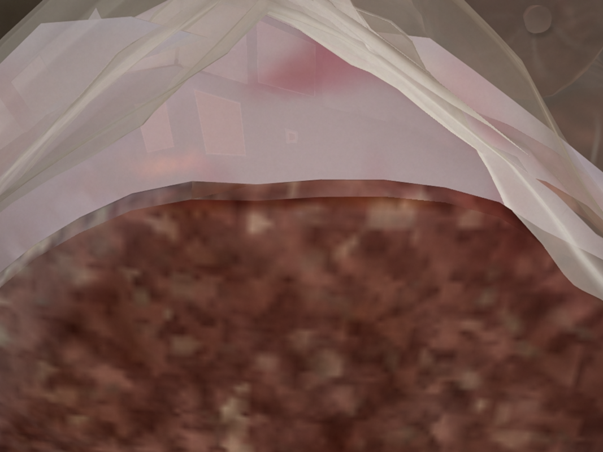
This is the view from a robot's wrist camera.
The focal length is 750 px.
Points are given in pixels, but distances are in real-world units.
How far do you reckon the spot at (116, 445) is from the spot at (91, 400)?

The segment joining the spot at (116, 445) and the spot at (91, 400) has a length of 0.8 centimeters.

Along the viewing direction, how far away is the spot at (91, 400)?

Relative to the camera, the spot at (91, 400) sits at a depth of 9.4 centimeters.

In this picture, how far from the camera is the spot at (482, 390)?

From the viewpoint of this photo, the spot at (482, 390) is 9.4 centimeters away.

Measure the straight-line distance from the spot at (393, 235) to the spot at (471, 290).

Taking depth into account, the spot at (393, 235) and the spot at (471, 290) are 1.2 centimeters apart.

